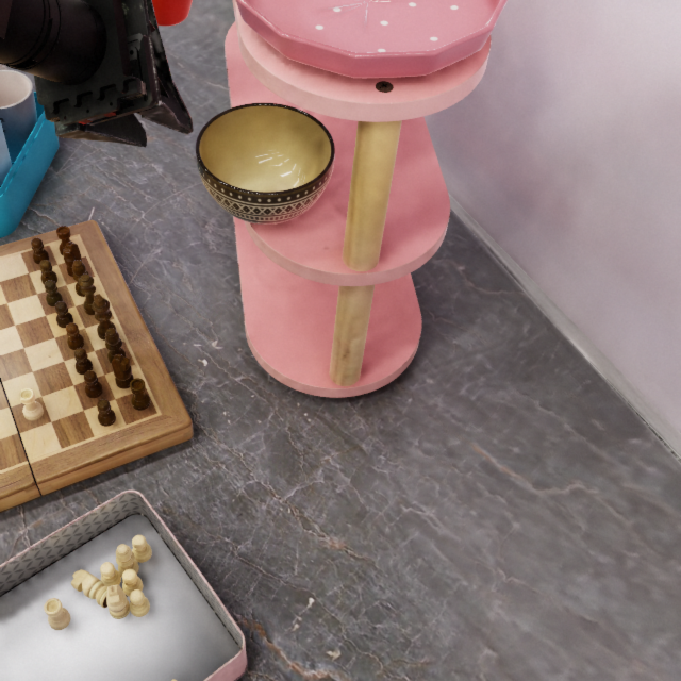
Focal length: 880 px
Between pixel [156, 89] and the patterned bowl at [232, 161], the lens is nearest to pixel [156, 89].
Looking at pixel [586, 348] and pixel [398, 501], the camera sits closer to pixel [398, 501].
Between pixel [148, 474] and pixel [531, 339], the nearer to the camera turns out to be pixel [148, 474].
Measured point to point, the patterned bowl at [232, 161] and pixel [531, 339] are 0.374 metres apart.
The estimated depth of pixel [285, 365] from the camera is 0.846 metres.
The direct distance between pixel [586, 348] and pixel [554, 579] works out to 0.275 metres.
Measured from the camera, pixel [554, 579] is 0.760 metres away.
